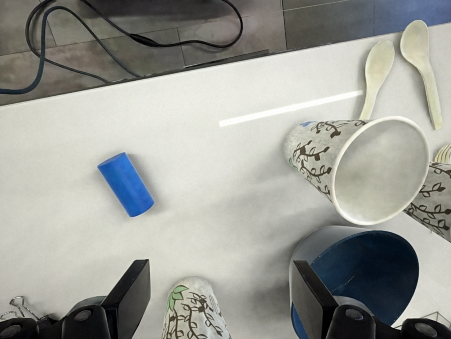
Input: I'd like to know the vertical offset, gripper frame, from my fingers' line to the black binder clip. I need it in inches.
Output: 5.4 down
Input: I'd like to know the vertical offset, gripper frame, from my fingers' line to the blue cylinder located at (127, 182). I need it in inches.
Output: 1.1 up
Input: I'd like to know the vertical offset, gripper frame, from my fingers' line to the paper cup located at (370, 188). I need it in inches.
Output: 0.9 up
Input: I'd like to know the vertical offset, gripper frame, from my fingers' line to point (178, 178). I need it in inches.
Output: 1.0 up
Input: I'd like to know the vertical offset, gripper frame, from my fingers' line to point (396, 94). I need it in inches.
Output: 4.9 up
